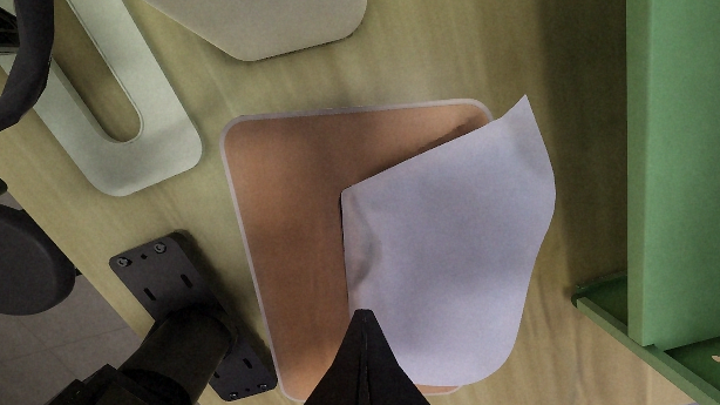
Q1. Could you estimate how far the surface at (270, 195) is from the camera (metres)? Number only.
A1. 0.102

Q2. Between the tissue box at pixel (226, 129) and the box lid at pixel (148, 92), which is further from where the shot was taken?
A2. box lid

Q3. How far from the camera would you say the surface at (26, 169) is (metres)? Number only.
A3. 0.178

Q4. Give me the range from the camera to the white tissue at pixel (491, 221). Give it in metres. Number only.
A4. 0.088

Q5. What depth would a depth sensor at the camera report for the surface at (684, 90) (metres)? Number only.
A5. 0.111

